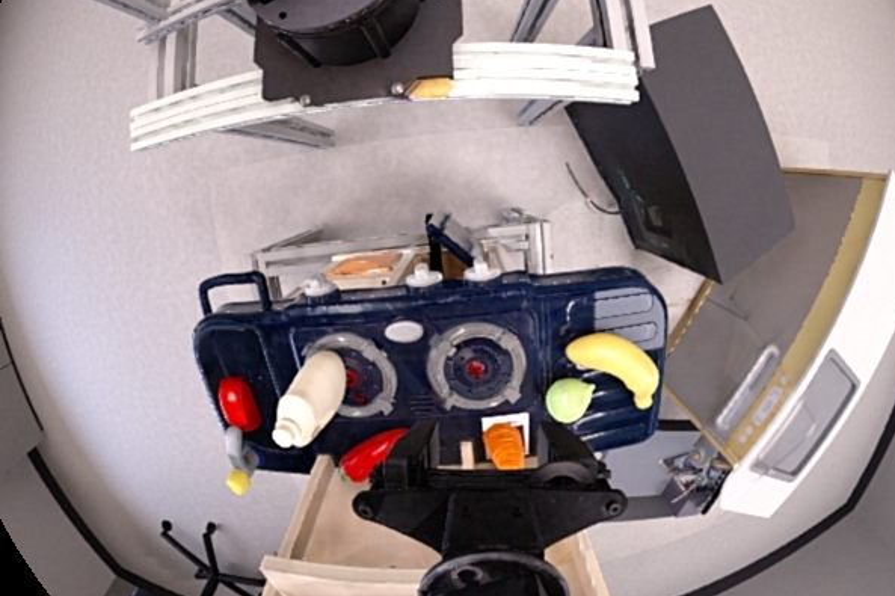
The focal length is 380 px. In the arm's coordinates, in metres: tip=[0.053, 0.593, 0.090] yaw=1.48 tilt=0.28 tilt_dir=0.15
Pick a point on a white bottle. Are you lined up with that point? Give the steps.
White bottle: pixel (317, 409)
Going straight down, the gripper lands at: (476, 344)
Gap right in the image: about -0.110 m
Gap up in the image: about -0.017 m
Image right, in the arm's axes = (cos(yaw), sin(yaw)) = (cos(1.48), sin(1.48)) = (0.091, 0.996)
Image up, in the arm's axes = (-sin(yaw), cos(yaw)) = (-0.996, 0.091)
Move = gap right * image right + gap up * image up = -0.110 * (0.091, 0.996) + (-0.017) * (-0.996, 0.091) = (0.007, -0.111) m
New position = tip + move = (0.053, 0.593) + (0.007, -0.111) = (0.060, 0.482) m
Length of the move = sqrt(0.007^2 + (-0.111)^2) = 0.111 m
Lined up (within 0.02 m)? 0.111 >= 0.02, so no
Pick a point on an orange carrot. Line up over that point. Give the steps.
Orange carrot: pixel (509, 445)
Going straight down, the gripper lands at: (476, 344)
Gap right in the image: about 0.027 m
Gap up in the image: about -0.087 m
Image right, in the arm's axes = (cos(yaw), sin(yaw)) = (cos(1.48), sin(1.48)) = (0.091, 0.996)
Image up, in the arm's axes = (-sin(yaw), cos(yaw)) = (-0.996, 0.091)
Move = gap right * image right + gap up * image up = 0.027 * (0.091, 0.996) + (-0.087) * (-0.996, 0.091) = (0.089, 0.019) m
New position = tip + move = (0.053, 0.593) + (0.089, 0.019) = (0.142, 0.612) m
Length of the move = sqrt(0.089^2 + 0.019^2) = 0.091 m
Lined up already (within 0.02 m)? 0.091 >= 0.02, so no
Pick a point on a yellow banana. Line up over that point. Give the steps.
Yellow banana: pixel (645, 382)
Going straight down, the gripper lands at: (476, 344)
Gap right in the image: about 0.138 m
Gap up in the image: about -0.030 m
Image right, in the arm's axes = (cos(yaw), sin(yaw)) = (cos(1.48), sin(1.48)) = (0.091, 0.996)
Image up, in the arm's axes = (-sin(yaw), cos(yaw)) = (-0.996, 0.091)
Move = gap right * image right + gap up * image up = 0.138 * (0.091, 0.996) + (-0.030) * (-0.996, 0.091) = (0.042, 0.135) m
New position = tip + move = (0.053, 0.593) + (0.042, 0.135) = (0.095, 0.728) m
Length of the move = sqrt(0.042^2 + 0.135^2) = 0.141 m
Lined up already (within 0.02 m)? 0.141 >= 0.02, so no
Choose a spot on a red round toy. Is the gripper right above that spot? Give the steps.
Red round toy: pixel (239, 390)
Going straight down, the gripper lands at: (476, 344)
Gap right in the image: about -0.234 m
Gap up in the image: about -0.063 m
Image right, in the arm's axes = (cos(yaw), sin(yaw)) = (cos(1.48), sin(1.48)) = (0.091, 0.996)
Image up, in the arm's axes = (-sin(yaw), cos(yaw)) = (-0.996, 0.091)
Move = gap right * image right + gap up * image up = -0.234 * (0.091, 0.996) + (-0.063) * (-0.996, 0.091) = (0.041, -0.239) m
New position = tip + move = (0.053, 0.593) + (0.041, -0.239) = (0.094, 0.354) m
Length of the move = sqrt(0.041^2 + (-0.239)^2) = 0.242 m
Lined up (within 0.02 m)? 0.242 >= 0.02, so no
